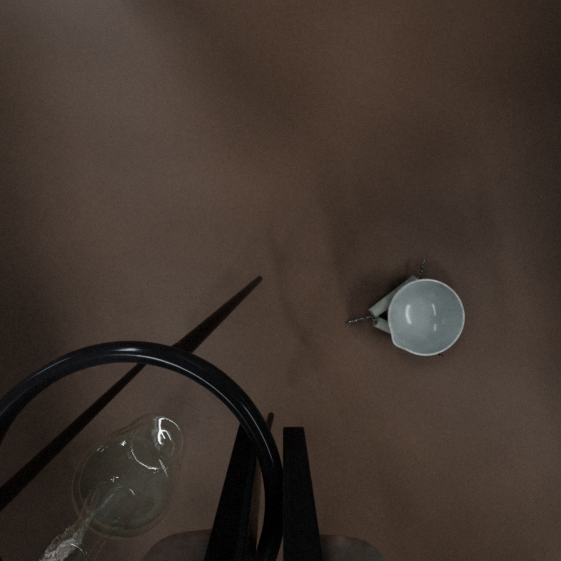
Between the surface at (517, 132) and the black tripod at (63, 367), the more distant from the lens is the surface at (517, 132).
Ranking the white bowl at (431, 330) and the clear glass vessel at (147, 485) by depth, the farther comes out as the white bowl.
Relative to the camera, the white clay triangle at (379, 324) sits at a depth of 20.6 cm.
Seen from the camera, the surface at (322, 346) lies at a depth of 21.8 cm.
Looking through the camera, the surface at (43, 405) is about 21.4 cm away.
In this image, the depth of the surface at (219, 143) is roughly 21.2 cm.
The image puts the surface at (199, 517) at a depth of 21.8 cm.
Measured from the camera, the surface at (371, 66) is 21.4 cm away.
